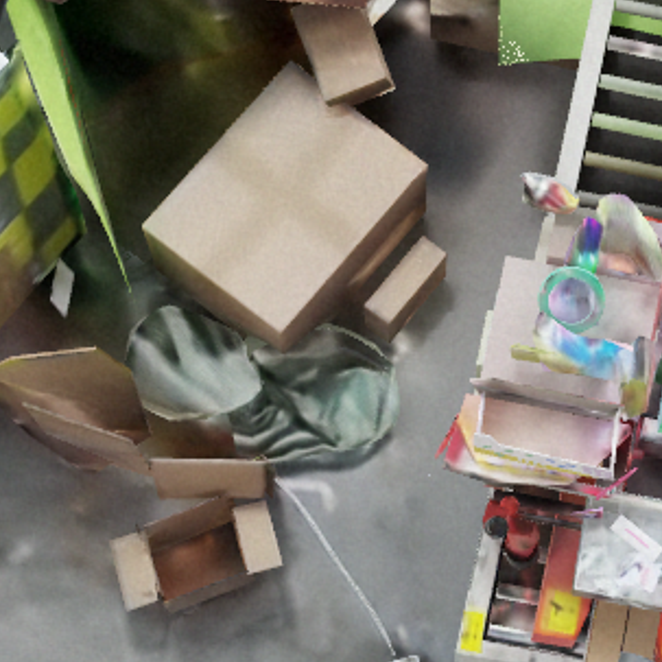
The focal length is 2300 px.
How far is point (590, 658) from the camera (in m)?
3.830
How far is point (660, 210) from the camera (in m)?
4.158
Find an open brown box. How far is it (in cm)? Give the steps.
Pixel: (219, 556)
Edge pixels: (109, 540), (272, 528)
Span in the image = sqrt((272 - 109)^2 + (540 - 528)^2) = 163 px
Real span: about 31.5 cm
Distance from the camera = focal length * real span / span in the image = 2300 * 31.5 / 163 = 444.5 cm
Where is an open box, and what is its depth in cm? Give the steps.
Pixel: (582, 405)
Edge pixels: (534, 464), (550, 388)
Span in the image = sqrt((550 - 534)^2 + (464 - 388)^2) = 78 px
Real span: about 12.5 cm
Distance from the camera = focal length * real span / span in the image = 2300 * 12.5 / 78 = 368.6 cm
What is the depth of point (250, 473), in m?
4.349
